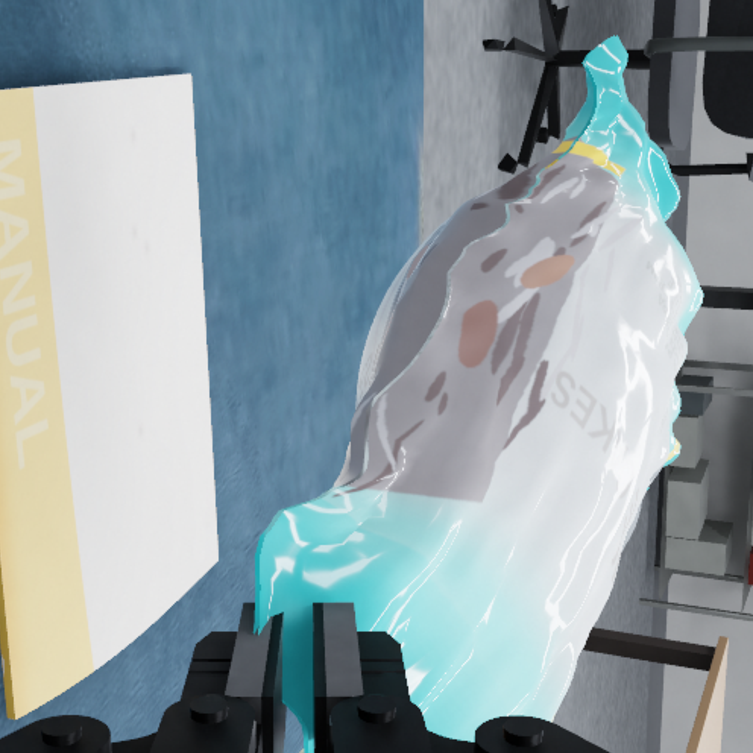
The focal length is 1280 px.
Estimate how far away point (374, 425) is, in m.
0.25
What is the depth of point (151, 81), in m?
0.48
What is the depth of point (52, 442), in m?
0.44
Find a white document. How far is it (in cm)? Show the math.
Pixel: (94, 278)
Endpoints: (68, 83), (124, 648)
Apparent size = sqrt((124 - 68)**2 + (648 - 83)**2) = 568 px
Physical size ~ 20.7 cm
Distance = focal length * physical size / apparent size = 1280 * 20.7 / 568 = 46.6 cm
